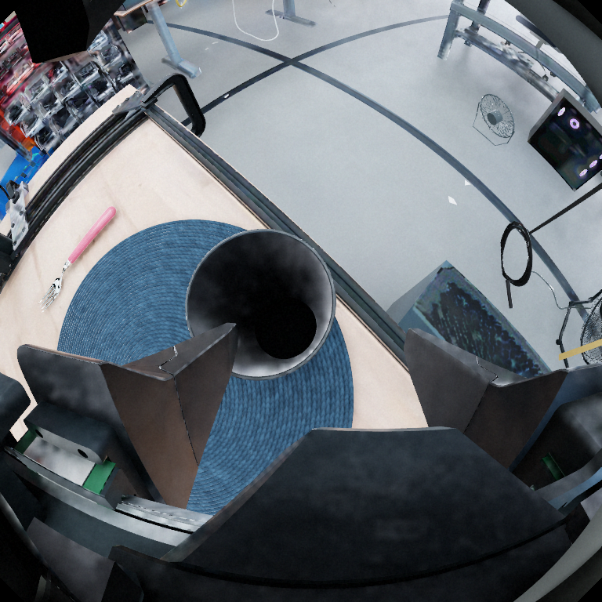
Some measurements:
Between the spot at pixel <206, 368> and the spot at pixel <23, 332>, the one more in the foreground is the spot at pixel <206, 368>.
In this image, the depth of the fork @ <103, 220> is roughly 29.4 cm.
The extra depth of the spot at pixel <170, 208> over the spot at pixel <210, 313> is 13.9 cm.
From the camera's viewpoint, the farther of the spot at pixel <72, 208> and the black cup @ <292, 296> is the spot at pixel <72, 208>.
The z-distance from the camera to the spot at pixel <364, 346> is 25.7 cm.
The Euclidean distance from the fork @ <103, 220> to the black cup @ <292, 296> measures 27.3 cm.
